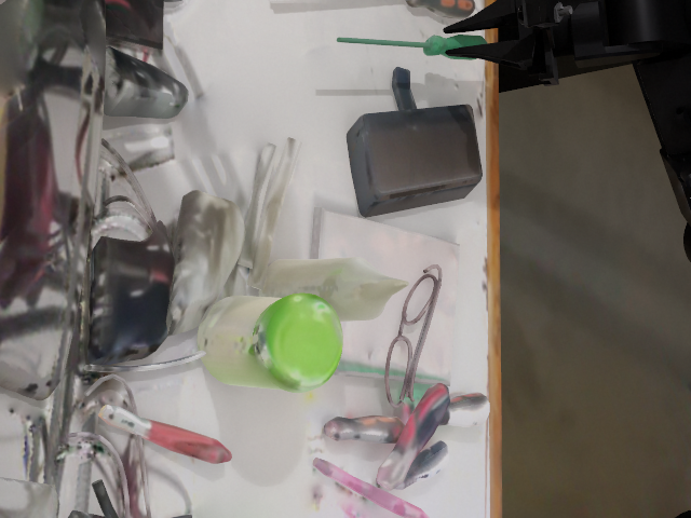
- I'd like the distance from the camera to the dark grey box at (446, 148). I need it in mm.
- I'd say 1366 millimeters.
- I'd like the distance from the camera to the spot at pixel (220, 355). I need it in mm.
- I'd say 1133 millimeters.
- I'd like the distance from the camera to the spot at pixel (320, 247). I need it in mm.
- I'd say 1249 millimeters.
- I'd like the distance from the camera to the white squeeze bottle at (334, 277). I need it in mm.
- I'd say 1138 millimeters.
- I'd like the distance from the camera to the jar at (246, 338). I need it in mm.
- I'd say 1108 millimeters.
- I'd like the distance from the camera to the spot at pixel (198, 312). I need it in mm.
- I'd say 1134 millimeters.
